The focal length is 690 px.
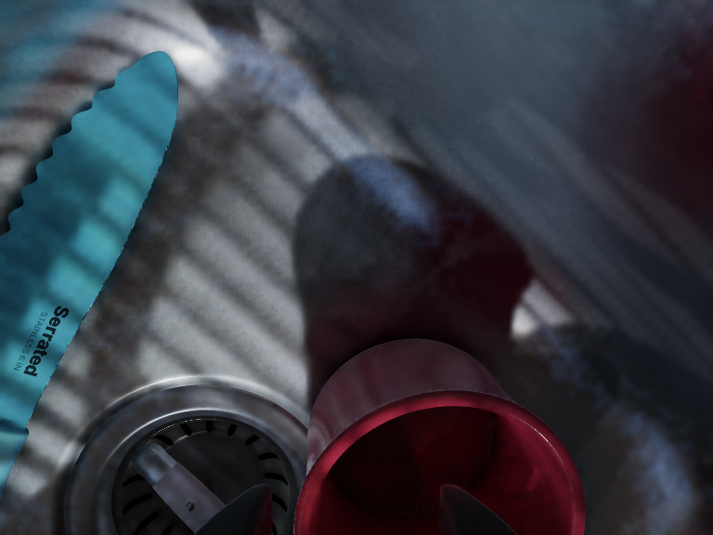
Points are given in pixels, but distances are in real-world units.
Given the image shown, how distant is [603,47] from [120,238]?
0.186 meters

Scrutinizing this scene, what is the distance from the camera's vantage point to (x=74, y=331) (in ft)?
0.853

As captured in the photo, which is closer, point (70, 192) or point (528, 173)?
point (528, 173)

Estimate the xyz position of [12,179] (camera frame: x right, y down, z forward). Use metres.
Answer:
(-0.124, -0.032, 0.249)

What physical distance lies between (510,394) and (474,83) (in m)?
0.152

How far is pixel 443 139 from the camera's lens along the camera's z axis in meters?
0.243

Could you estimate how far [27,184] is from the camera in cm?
25.2

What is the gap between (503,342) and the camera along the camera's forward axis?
0.289 meters

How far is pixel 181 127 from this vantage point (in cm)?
26.1

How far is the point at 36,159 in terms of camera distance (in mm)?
250

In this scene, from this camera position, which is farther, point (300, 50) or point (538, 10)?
point (300, 50)

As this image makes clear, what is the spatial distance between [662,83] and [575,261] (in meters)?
0.127

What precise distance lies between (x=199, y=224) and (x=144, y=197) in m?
0.024

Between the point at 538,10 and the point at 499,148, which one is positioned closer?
the point at 538,10

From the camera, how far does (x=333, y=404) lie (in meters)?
0.251

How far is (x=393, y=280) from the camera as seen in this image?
0.921 feet

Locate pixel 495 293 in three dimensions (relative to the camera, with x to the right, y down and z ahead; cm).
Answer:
(5.6, 1.0, 28.1)
